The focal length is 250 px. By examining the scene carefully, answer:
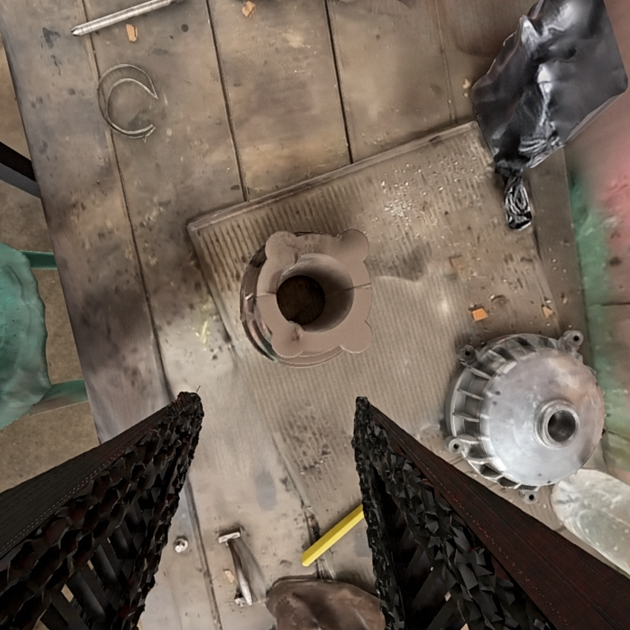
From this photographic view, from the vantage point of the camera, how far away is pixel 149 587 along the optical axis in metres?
0.06

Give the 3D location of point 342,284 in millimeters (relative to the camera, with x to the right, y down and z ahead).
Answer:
(23, -25, 223)

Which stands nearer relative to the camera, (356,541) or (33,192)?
(356,541)

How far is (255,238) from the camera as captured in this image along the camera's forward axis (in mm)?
294

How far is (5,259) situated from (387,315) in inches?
25.24

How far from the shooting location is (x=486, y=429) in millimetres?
296

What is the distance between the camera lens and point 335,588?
0.989 feet

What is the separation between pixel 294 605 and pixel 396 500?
15.33 inches

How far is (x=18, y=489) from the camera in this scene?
1.48 inches

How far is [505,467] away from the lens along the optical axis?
0.30 m

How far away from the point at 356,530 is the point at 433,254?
35.9 centimetres

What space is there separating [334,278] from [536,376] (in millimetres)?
261

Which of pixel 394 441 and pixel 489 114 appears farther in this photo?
pixel 489 114

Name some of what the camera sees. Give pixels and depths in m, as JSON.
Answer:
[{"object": "yellow handled wire brush", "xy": [310, 557], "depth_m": 0.292}, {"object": "black plastic bag", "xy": [523, 91], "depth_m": 0.278}, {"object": "open metal ring", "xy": [135, 138], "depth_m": 0.270}, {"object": "grey metal finned cover", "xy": [517, 420], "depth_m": 0.295}, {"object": "finned engine cylinder", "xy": [325, 344], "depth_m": 0.194}, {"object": "metal rod", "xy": [110, 20], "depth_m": 0.266}]

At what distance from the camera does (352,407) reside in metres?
0.31

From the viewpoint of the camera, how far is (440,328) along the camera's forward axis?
0.33 m

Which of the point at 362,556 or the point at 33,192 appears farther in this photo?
the point at 33,192

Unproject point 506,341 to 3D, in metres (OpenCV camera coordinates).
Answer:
(0.232, 0.035, 0.326)
